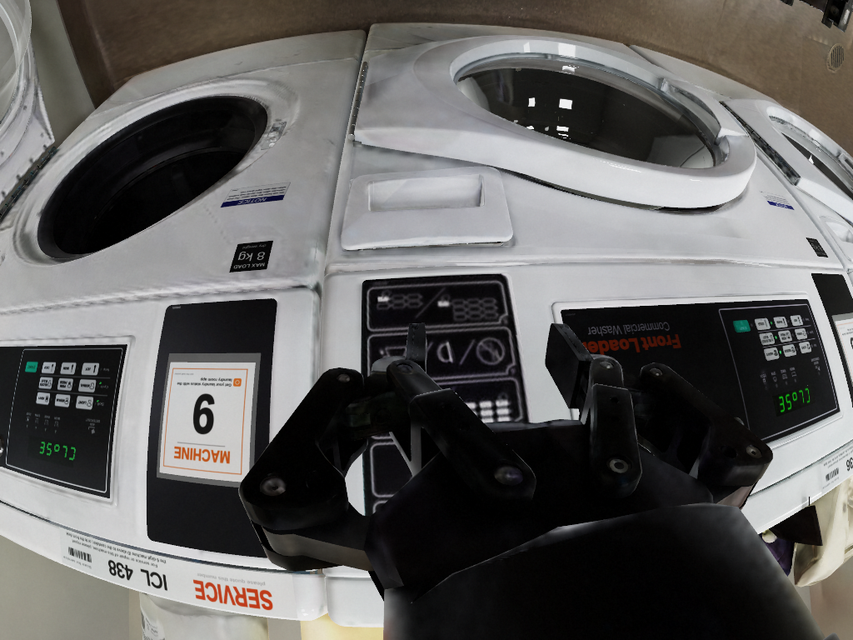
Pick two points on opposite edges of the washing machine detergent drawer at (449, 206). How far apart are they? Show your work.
Real size ≈ 13.7 cm
Edges: (345, 212), (506, 203)
Size in pixels = √((506 - 345)² + (212 - 203)²) = 161 px
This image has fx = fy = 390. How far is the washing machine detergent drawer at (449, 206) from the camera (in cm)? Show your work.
Distance = focal length × real size / size in pixels = 390 × 13.7 / 161 = 33.2 cm
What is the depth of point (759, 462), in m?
0.07
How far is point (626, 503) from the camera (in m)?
0.07
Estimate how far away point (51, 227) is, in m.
0.41
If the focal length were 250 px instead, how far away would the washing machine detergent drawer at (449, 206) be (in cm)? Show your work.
Distance = focal length × real size / size in pixels = 250 × 13.7 / 161 = 21.3 cm
